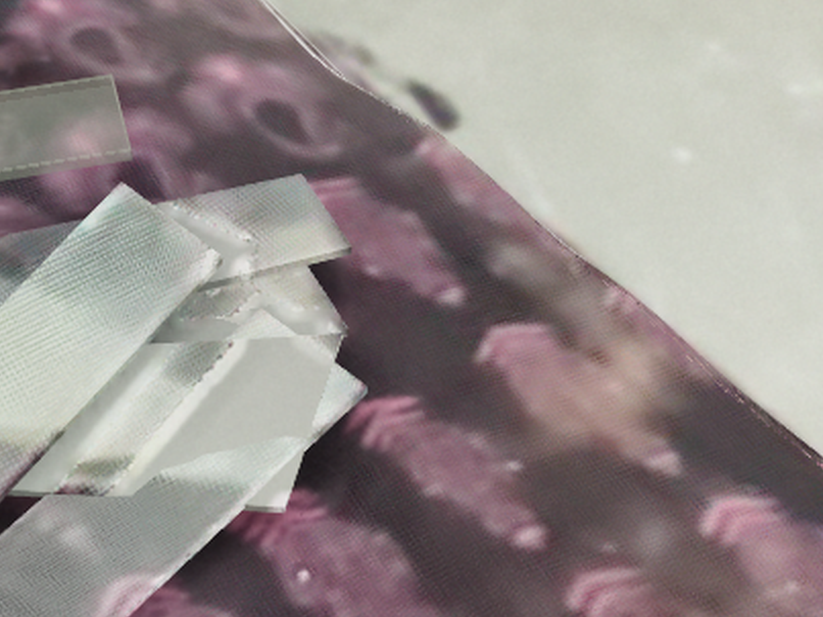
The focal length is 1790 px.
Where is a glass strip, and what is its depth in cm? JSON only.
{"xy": [241, 376], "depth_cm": 34.3}
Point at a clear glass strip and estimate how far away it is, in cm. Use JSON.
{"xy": [41, 137], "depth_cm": 39.2}
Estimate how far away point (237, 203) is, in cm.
37.1
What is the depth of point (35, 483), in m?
0.331
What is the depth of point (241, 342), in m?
0.347
